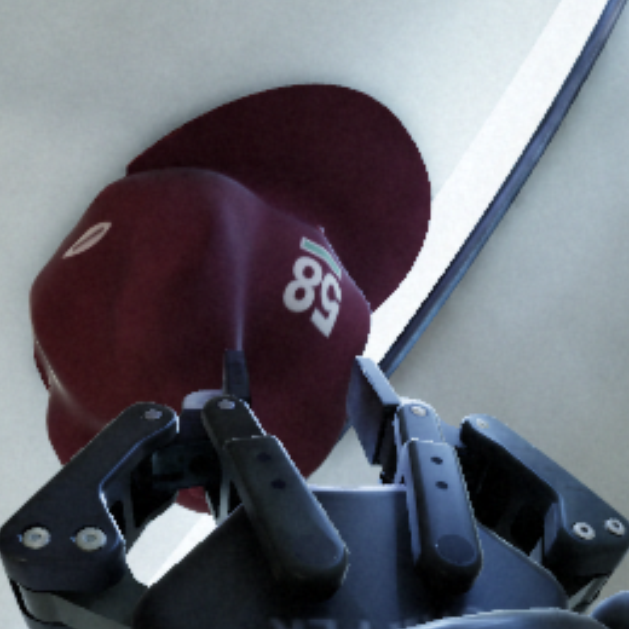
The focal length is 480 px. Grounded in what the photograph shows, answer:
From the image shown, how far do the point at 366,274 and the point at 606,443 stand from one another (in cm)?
17.6

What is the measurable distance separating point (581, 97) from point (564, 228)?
0.309 ft

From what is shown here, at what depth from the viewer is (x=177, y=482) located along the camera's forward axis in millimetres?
113

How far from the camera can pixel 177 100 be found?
234mm

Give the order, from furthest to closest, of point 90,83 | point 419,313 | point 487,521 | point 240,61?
point 419,313, point 240,61, point 90,83, point 487,521

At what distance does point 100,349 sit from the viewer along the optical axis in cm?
19.6

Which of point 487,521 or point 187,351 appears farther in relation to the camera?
point 187,351

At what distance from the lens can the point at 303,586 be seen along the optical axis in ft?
0.213

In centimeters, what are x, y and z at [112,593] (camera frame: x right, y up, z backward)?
(-3.3, -4.8, -6.8)

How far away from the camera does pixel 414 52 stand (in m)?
0.260

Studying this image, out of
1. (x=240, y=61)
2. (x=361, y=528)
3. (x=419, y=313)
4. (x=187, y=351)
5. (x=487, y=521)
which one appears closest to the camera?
(x=361, y=528)

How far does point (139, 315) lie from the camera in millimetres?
186

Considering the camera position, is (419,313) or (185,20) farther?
(419,313)

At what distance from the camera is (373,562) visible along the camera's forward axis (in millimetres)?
78

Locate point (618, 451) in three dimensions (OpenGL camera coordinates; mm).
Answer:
(127, -47, -168)

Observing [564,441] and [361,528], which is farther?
[564,441]

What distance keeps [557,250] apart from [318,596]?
0.738ft

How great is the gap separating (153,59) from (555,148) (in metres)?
0.225

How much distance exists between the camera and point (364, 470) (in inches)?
11.14

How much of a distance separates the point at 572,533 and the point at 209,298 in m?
0.153

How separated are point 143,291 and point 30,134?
11.8 cm

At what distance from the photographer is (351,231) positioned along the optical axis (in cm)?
28.7

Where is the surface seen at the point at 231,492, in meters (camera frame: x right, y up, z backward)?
(-0.017, -0.037, -0.096)
